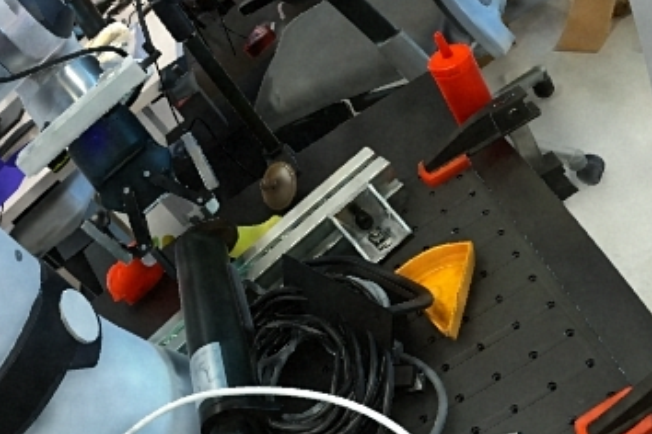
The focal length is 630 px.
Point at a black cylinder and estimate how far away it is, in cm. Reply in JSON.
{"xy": [218, 344], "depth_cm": 39.4}
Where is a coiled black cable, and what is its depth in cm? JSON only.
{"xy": [376, 388], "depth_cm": 36.6}
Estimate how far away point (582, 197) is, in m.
1.375
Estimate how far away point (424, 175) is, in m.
0.489
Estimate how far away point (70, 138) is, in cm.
46.7
